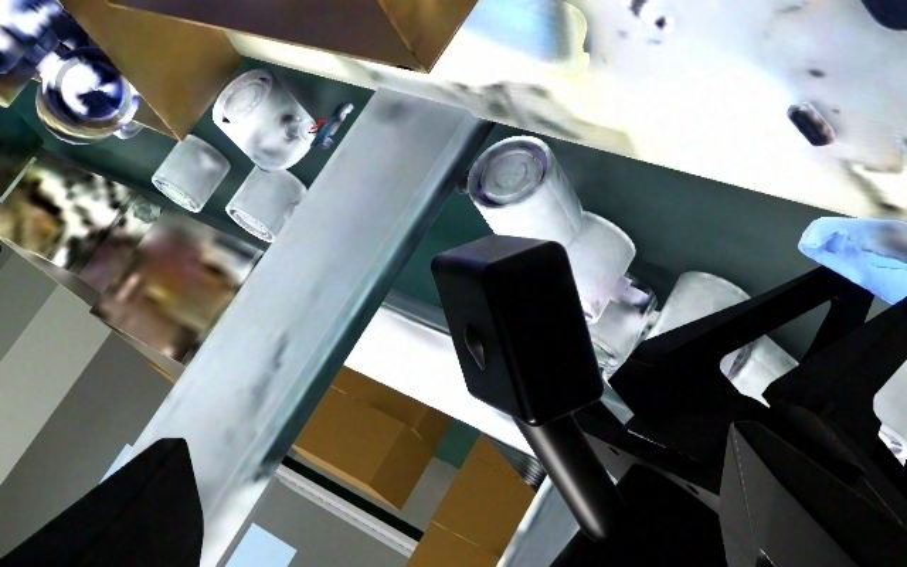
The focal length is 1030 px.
the surface at x=741, y=306 left or right of hand: Right
closer_to_gripper the surface at x=873, y=420 vs the surface at x=520, y=54: The surface at x=873, y=420
the surface at x=741, y=306 depth from viewpoint: 32 cm
